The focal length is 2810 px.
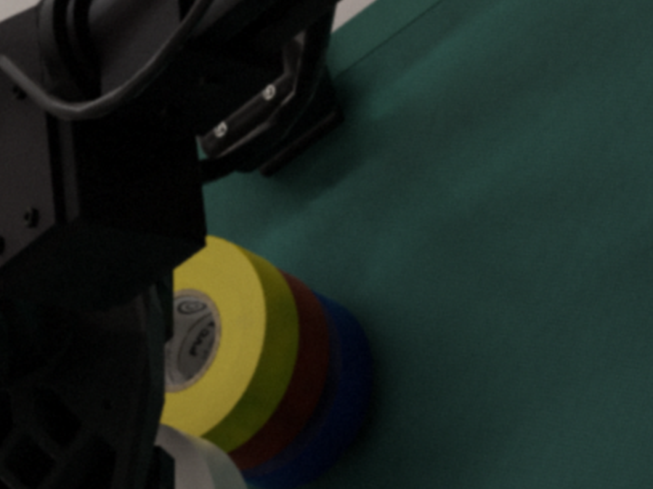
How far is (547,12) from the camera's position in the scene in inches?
39.25

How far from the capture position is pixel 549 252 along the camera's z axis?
0.96 meters

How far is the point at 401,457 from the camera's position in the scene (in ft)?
3.21

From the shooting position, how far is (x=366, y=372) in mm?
990

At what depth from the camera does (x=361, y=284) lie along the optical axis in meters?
1.01

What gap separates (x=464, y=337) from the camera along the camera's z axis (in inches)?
38.44

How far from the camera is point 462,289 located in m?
0.98

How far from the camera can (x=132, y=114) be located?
0.62 meters
